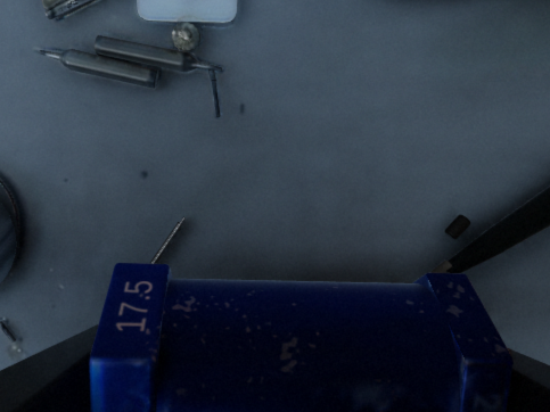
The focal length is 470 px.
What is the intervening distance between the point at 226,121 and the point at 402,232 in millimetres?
56

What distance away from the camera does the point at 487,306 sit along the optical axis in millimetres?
134

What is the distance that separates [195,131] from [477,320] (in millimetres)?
79

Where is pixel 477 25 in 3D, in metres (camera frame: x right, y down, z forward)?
(0.052, -0.046, 0.127)

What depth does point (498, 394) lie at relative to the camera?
80 millimetres

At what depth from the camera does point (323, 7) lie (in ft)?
0.406

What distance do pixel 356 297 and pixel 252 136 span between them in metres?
0.054

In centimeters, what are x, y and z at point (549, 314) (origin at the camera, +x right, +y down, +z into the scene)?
(7.9, 3.2, 13.6)

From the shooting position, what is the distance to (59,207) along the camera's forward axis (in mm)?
121

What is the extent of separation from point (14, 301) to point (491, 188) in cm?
13.1

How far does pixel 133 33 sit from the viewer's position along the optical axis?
12.0cm

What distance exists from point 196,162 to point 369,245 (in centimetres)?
5.1

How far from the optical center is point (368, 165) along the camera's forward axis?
0.419 feet

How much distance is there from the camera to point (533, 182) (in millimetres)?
132

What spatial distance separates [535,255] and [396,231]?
41mm

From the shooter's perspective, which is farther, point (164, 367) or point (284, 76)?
point (284, 76)

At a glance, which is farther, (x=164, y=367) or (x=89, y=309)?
(x=89, y=309)

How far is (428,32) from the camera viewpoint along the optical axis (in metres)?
0.127

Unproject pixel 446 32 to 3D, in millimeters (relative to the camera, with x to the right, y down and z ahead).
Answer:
(44, -44, 127)

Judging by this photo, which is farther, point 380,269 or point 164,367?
point 380,269

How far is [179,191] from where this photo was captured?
0.124 meters
